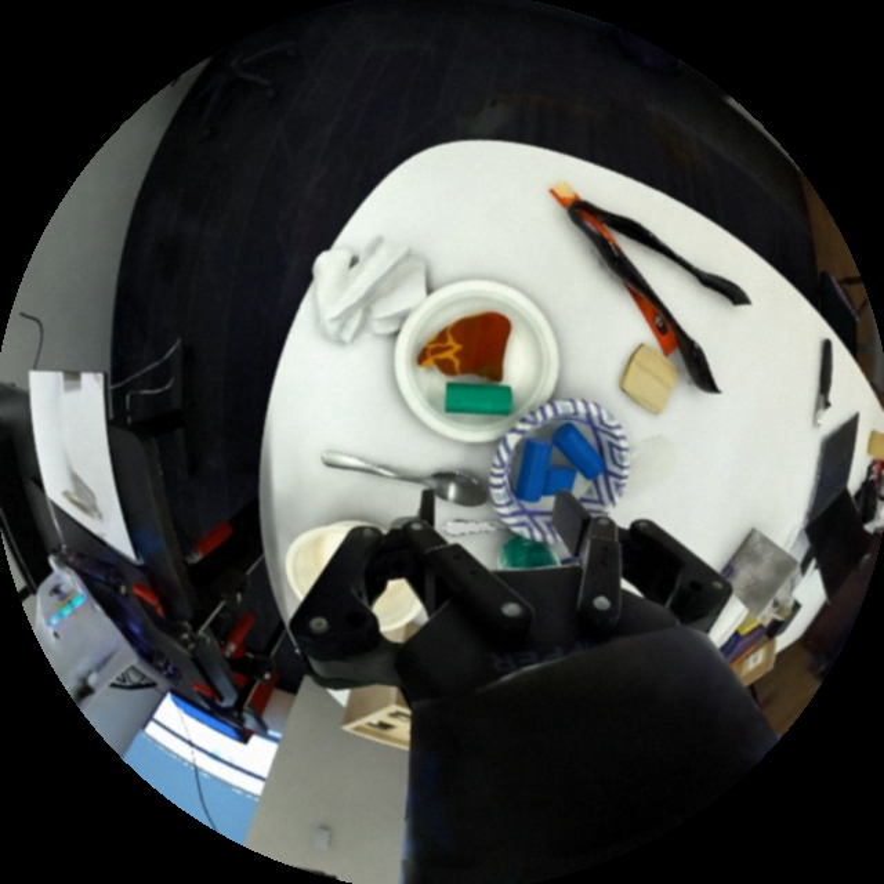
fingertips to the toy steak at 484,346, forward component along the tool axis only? 130 mm ahead.
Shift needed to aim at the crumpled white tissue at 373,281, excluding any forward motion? Shift 85 mm left and 144 mm up.
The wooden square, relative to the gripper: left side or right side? From what I can see, right.
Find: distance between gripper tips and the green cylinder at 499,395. About 126 mm.
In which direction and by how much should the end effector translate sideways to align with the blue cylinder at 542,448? Something like 66 mm right.
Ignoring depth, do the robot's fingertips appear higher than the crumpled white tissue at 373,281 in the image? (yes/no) No.
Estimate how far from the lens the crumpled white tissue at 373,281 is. Around 231 mm.
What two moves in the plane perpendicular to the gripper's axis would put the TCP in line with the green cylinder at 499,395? It's 23 mm right and 44 mm up in the gripper's frame.
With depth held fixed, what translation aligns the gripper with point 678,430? Just 265 mm right and 9 mm up.
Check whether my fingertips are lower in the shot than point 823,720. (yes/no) No.
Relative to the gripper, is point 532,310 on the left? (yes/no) no
